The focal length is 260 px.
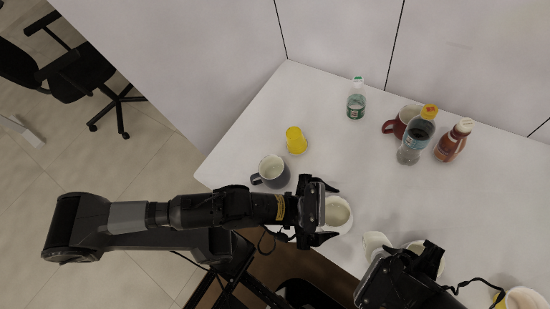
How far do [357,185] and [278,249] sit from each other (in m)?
0.803

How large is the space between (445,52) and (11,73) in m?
2.057

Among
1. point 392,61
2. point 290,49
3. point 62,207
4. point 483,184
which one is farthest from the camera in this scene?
point 290,49

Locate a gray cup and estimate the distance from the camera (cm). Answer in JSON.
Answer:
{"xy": [280, 171], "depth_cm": 82.0}

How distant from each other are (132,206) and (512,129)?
94.9 centimetres

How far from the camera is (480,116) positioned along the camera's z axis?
2.469 ft

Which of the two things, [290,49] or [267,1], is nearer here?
[267,1]

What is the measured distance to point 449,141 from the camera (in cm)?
66.3

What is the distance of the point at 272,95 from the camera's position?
3.259 ft

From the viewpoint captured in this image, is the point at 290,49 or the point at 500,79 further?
the point at 290,49

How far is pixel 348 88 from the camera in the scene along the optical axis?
0.930 metres

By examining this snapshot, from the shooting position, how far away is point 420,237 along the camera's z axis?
2.192ft

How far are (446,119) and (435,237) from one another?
364 millimetres

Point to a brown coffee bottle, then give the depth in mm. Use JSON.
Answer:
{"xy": [449, 142], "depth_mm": 664}

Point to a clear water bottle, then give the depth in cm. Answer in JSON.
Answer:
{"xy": [356, 91], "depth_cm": 73.8}

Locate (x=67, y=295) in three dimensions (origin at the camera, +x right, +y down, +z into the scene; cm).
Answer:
(-123.6, 84.3, 155.8)

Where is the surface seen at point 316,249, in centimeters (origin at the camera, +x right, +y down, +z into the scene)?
(11.2, 25.8, 71.1)

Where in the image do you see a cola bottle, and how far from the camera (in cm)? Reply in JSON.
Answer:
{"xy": [412, 144], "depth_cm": 64.4}

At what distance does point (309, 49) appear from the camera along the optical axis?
0.950m

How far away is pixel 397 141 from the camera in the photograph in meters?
0.800

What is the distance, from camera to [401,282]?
0.325 metres
